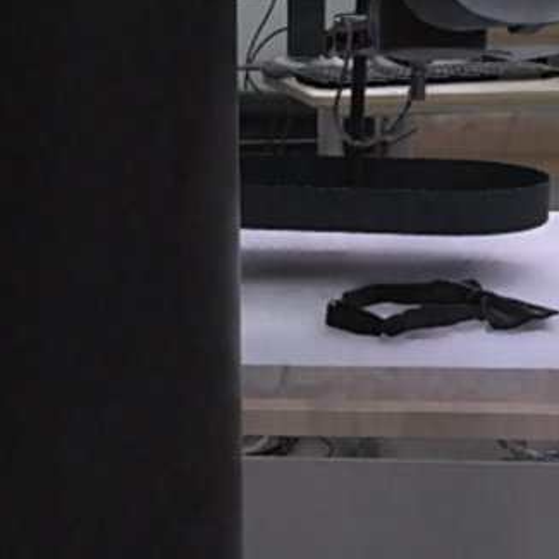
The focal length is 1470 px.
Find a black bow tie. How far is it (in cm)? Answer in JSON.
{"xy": [494, 307], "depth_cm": 94.1}
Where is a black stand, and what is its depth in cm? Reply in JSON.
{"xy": [298, 205], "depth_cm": 101.8}
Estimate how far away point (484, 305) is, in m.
0.936
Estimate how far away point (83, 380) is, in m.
0.603
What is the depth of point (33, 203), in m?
0.587
